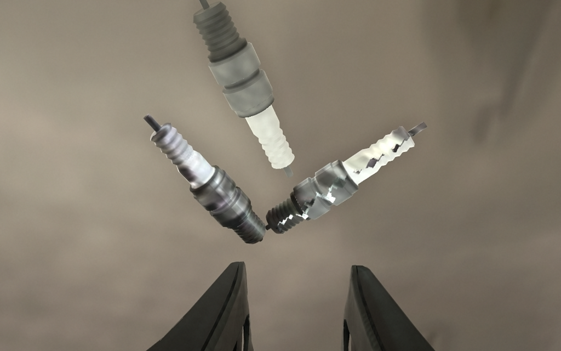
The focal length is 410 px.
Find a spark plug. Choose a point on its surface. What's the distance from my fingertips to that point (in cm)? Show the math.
Where the fingertips would meet: at (294, 286), depth ≈ 10.0 cm
Spark plug: at (250, 229), depth ≈ 19.4 cm
Forward = object depth - fingertip depth = 19.4 - 10.0 = 9.4 cm
Right of the fingertips ≈ -1.8 cm
Down from the fingertips ≈ -0.2 cm
Straight-line distance = sqrt(forward^2 + right^2 + down^2) = sqrt(9.4^2 + (-1.8)^2 + (-0.2)^2) = 9.6 cm
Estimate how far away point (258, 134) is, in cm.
16.9
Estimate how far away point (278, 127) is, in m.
0.170
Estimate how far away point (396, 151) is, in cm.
17.8
